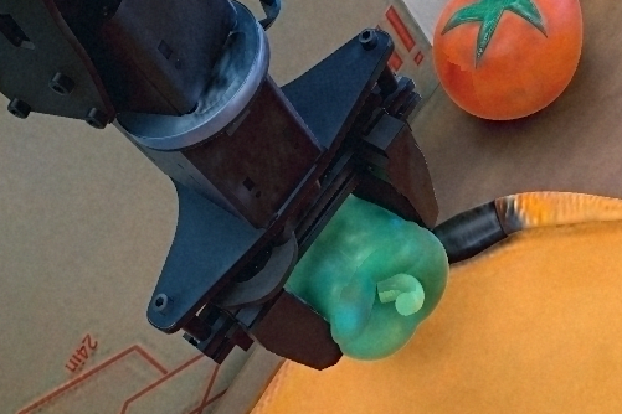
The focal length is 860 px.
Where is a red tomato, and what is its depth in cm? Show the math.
Location: (502, 34)
Edges: (433, 47), (581, 47)
Span in pixels = 581 - 433 = 148 px
True span ≈ 5.7 cm
Depth = focal length · true span / span in pixels = 860 · 5.7 / 148 = 33.1 cm
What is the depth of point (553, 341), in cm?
29.7
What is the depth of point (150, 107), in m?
0.18
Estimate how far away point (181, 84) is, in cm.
17.9
